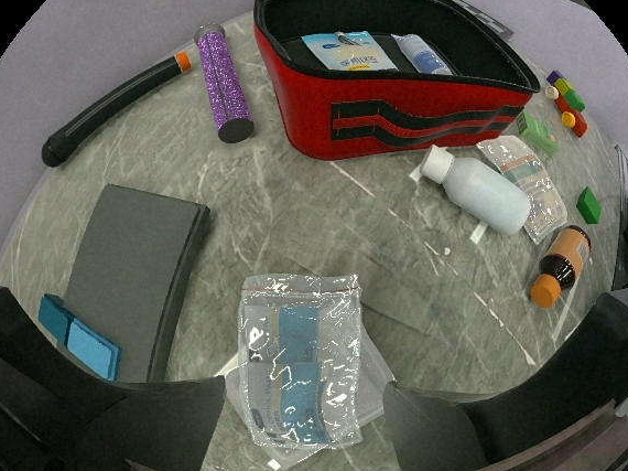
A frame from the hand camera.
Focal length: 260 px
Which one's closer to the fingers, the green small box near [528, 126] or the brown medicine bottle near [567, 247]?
brown medicine bottle
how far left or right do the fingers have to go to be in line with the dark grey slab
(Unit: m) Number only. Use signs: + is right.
-0.143
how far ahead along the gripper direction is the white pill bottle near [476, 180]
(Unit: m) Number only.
0.092
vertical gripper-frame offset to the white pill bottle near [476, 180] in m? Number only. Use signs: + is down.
-0.091
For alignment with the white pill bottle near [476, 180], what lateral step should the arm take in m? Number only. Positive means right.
+0.132
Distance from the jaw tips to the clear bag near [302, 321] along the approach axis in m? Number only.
0.046
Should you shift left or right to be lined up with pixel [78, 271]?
left
